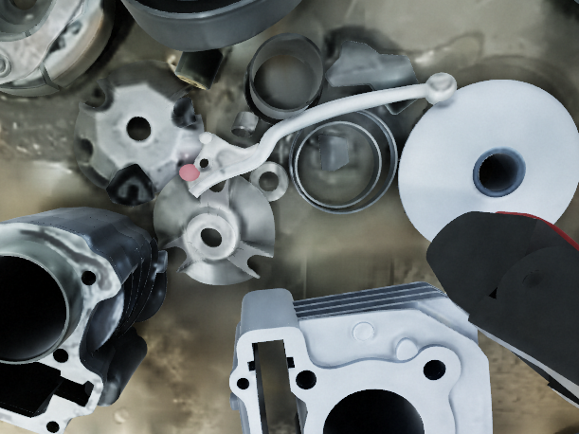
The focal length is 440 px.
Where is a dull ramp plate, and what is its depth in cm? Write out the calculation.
Location: (162, 108)
Endpoints: (85, 175), (189, 83)
Size in the image = √((189 − 85)² + (175 − 83)²) = 139 px
True size ≈ 9.4 cm
Depth = focal length × true size / size in the image = 440 × 9.4 / 139 = 29.8 cm
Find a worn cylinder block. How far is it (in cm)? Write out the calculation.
Location: (27, 311)
Endpoints: (6, 422), (78, 207)
Size in the image = √((78 − 6)² + (422 − 207)²) = 227 px
True size ≈ 13.5 cm
Depth = focal length × true size / size in the image = 440 × 13.5 / 227 = 26.2 cm
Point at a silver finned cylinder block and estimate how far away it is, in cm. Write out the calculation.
Location: (430, 431)
Endpoints: (240, 418), (490, 399)
Size in the image = √((490 − 240)² + (418 − 399)²) = 251 px
True size ≈ 12.5 cm
Depth = focal length × true size / size in the image = 440 × 12.5 / 251 = 21.9 cm
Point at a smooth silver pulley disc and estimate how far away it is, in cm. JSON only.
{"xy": [549, 134], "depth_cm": 26.0}
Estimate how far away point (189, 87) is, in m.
0.284
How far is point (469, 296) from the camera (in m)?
0.134
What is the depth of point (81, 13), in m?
0.257
